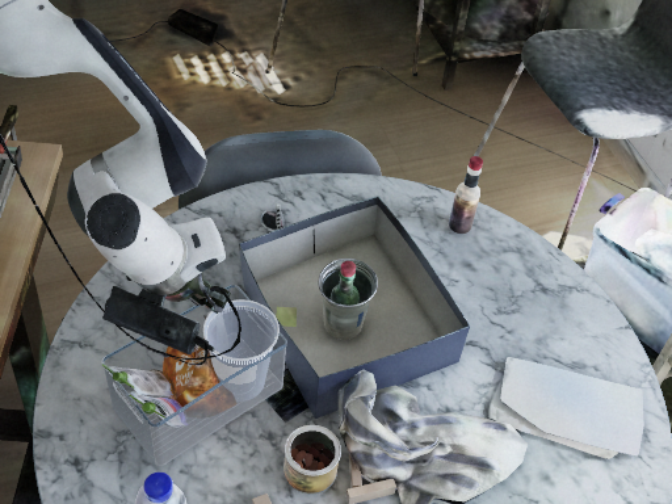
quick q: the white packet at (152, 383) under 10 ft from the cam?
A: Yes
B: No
A: Yes

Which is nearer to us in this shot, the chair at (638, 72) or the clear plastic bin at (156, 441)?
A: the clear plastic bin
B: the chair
A: the clear plastic bin

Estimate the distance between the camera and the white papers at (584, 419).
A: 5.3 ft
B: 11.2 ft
A: 5.3 ft

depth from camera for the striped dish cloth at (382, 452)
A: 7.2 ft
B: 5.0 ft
B: 5.0 ft

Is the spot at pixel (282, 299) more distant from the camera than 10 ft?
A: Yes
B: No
B: No

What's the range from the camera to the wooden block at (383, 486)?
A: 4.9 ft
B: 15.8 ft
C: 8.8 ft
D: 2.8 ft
A: 4.9 ft

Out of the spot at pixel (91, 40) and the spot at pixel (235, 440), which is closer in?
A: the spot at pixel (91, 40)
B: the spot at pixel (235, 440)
A: the spot at pixel (91, 40)

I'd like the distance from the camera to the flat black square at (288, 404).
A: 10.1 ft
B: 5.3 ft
B: 5.3 ft

